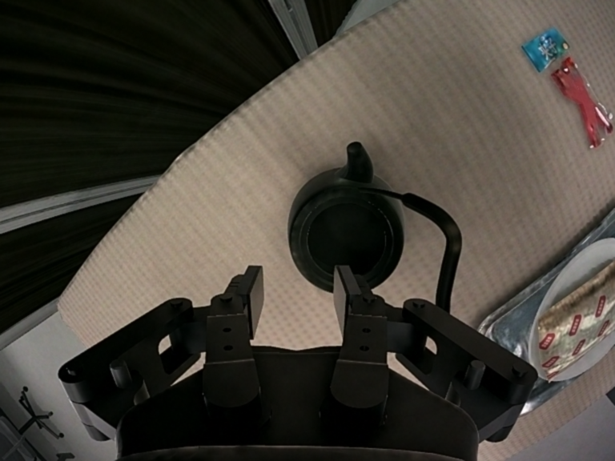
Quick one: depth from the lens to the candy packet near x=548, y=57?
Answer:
194 mm
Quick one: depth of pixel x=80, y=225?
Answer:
605 mm
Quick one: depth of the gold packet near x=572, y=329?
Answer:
223 mm
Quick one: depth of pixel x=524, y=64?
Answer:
205 mm
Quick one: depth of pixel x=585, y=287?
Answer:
225 mm
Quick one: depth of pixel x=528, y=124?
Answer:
219 mm
